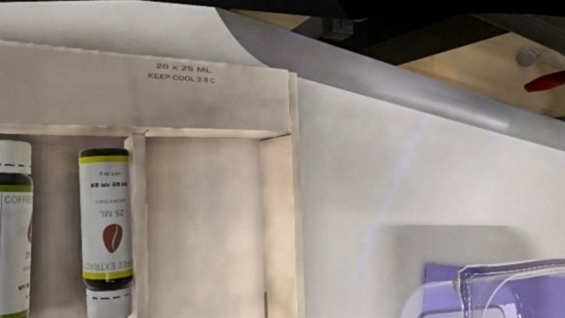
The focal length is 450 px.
Where along the depth axis is the point at (258,102), counting from the camera?
Roughly 9.6 inches from the viewpoint.

quick q: the point at (76,263) under 10 inches from the cam? Answer yes or no.
yes

Give me the depth of the point at (197,28).
10.0 inches from the camera.

Tell me how far into the scene the point at (204,133) sits, measured from the camera.
9.4 inches or so.

What is the depth value of the point at (324,59)?
The camera is 12.6 inches from the point at (324,59).

How far is the point at (123,102) from me, looking through this camera?
The point at (123,102) sits about 7.7 inches away.

